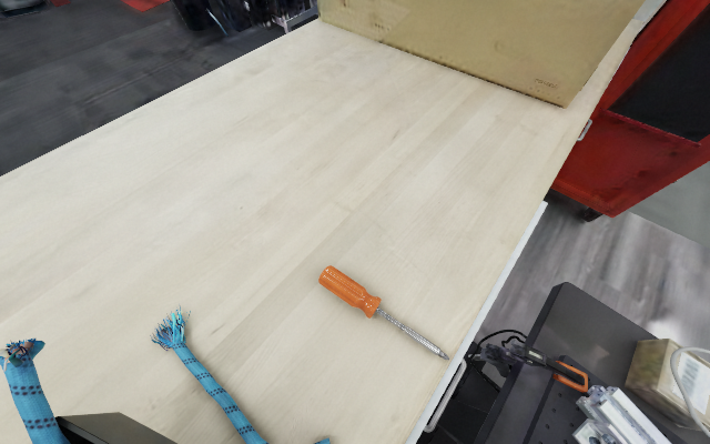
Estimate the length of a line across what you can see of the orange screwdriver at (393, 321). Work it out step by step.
Real span ≈ 18.7 cm
Edges: (321, 273), (449, 358)
Span in the image = √((449 - 321)² + (358 - 273)²) = 154 px
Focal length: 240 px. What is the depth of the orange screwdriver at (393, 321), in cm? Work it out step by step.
Distance from the camera = focal length · real span / span in the image = 240 · 18.7 / 154 = 29.1 cm
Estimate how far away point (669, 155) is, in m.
0.930
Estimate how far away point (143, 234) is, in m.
0.398
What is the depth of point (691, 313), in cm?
110.5
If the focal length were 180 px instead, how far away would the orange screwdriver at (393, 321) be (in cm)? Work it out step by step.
Distance from the camera = focal length · real span / span in the image = 180 · 18.7 / 154 = 21.9 cm
